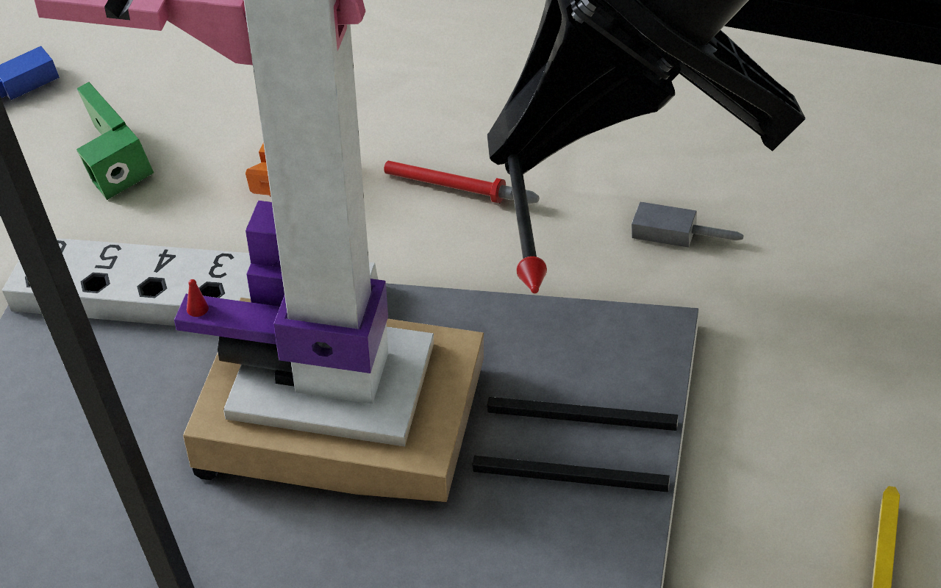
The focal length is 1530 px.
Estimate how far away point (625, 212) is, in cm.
68.8
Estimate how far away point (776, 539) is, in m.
0.56
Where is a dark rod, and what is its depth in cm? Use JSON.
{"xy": [536, 273], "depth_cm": 54.3}
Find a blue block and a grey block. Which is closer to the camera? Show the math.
Blue block: at (30, 67), depth ≈ 78.5 cm
Grey block: at (653, 215), depth ≈ 67.0 cm
Compare the depths: 67.0 < 78.5
Closer to the camera: grey block
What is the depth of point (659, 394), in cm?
59.8
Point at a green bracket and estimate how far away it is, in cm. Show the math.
Location: (120, 168)
Opposite edges: (77, 152), (126, 124)
Size in pixels = sqrt((126 - 77)^2 + (152 - 124)^2) = 56 px
Real size ≈ 2.6 cm
Distance = focal length * real size / size in pixels = 1530 * 2.6 / 56 = 71.0 cm
